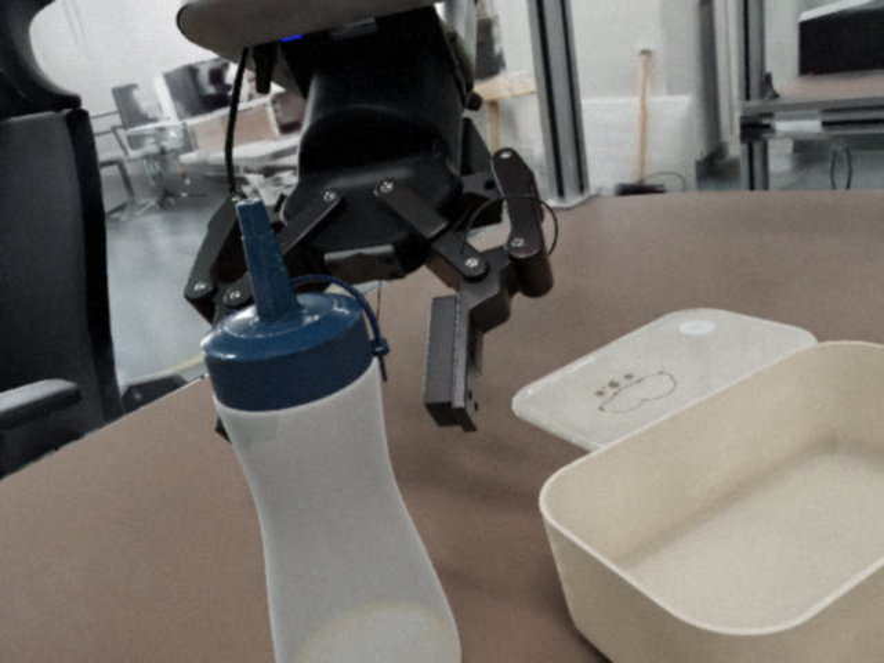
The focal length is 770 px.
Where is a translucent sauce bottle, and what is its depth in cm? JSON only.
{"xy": [375, 584], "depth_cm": 26.8}
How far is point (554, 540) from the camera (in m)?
0.29
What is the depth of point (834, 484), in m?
0.37
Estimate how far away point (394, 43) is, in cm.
34.7
